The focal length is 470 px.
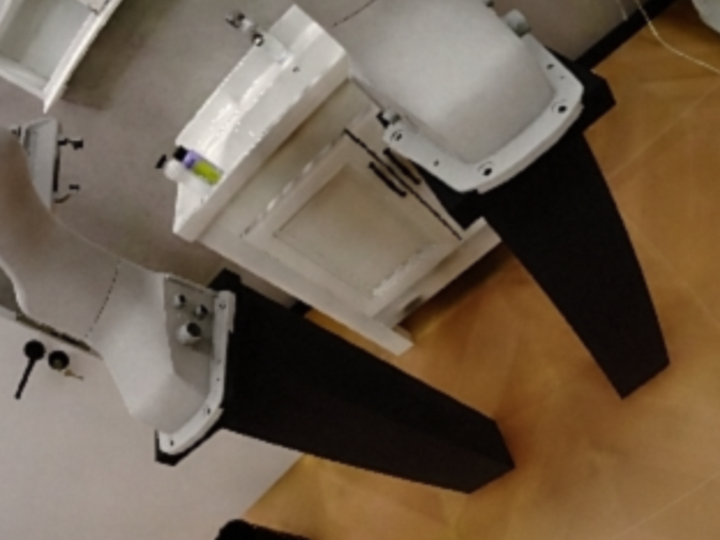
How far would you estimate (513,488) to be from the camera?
988 millimetres

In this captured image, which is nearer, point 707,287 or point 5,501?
point 707,287

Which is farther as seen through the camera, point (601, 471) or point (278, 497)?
point (278, 497)

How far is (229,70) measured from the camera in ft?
3.933

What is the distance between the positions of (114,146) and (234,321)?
101.1cm

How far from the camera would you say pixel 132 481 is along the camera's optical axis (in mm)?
1228

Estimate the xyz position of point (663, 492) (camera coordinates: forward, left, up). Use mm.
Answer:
(754, -646, -436)

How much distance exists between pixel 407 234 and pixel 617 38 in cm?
112.1

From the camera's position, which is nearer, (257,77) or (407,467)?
(407,467)

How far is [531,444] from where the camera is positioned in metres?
1.016

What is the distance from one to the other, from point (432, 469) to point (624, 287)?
1.701 feet

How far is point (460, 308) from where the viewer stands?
4.478 feet

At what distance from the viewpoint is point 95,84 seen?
1.095 m

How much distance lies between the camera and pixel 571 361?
105.3cm

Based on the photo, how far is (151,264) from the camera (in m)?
1.541

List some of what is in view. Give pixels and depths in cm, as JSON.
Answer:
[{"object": "vanity cabinet", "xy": [328, 236], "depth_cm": 107.2}]

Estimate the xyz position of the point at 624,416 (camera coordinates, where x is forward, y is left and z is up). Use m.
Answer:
(0.898, -0.600, -0.308)

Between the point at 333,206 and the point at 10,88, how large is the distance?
1000mm
